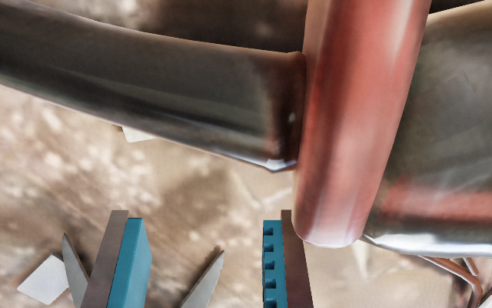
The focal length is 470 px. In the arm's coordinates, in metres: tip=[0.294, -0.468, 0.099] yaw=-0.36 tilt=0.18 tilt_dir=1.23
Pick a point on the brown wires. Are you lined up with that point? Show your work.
Brown wires: at (473, 295)
Spot straight below the gripper: (213, 171)
Offset right in the picture ≈ 0.078 m
Offset up in the picture ≈ -0.041 m
Picture right, in the arm's axes = (cos(yaw), sin(yaw)) = (cos(-0.36), sin(-0.36)) = (0.936, -0.352)
Picture up, in the arm's axes = (-sin(yaw), cos(yaw)) = (0.352, 0.936)
Move = offset right * picture right + offset up * picture up = 0.078 * (0.936, -0.352) + (-0.041) * (0.352, 0.936) = (0.059, -0.066) m
Target = tip + move = (0.294, -0.468) + (0.059, -0.066) = (0.353, -0.534) m
Length of the move = sqrt(0.059^2 + (-0.066)^2) = 0.089 m
Lined up (within 0.02 m)? 0.089 >= 0.02, so no
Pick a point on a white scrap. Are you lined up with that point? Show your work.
White scrap: at (40, 280)
Spot straight below the gripper: (213, 171)
Offset right in the picture ≈ -0.055 m
Offset up in the picture ≈ -0.040 m
Picture right, in the arm's axes = (cos(yaw), sin(yaw)) = (cos(-0.36), sin(-0.36)) = (0.936, -0.352)
Picture up, in the arm's axes = (-sin(yaw), cos(yaw)) = (0.352, 0.936)
Move = offset right * picture right + offset up * picture up = -0.055 * (0.936, -0.352) + (-0.040) * (0.352, 0.936) = (-0.066, -0.018) m
Target = tip + move = (0.294, -0.468) + (-0.066, -0.018) = (0.228, -0.486) m
Length of the move = sqrt((-0.066)^2 + (-0.018)^2) = 0.068 m
Lined up (within 0.02 m)? 0.068 >= 0.02, so no
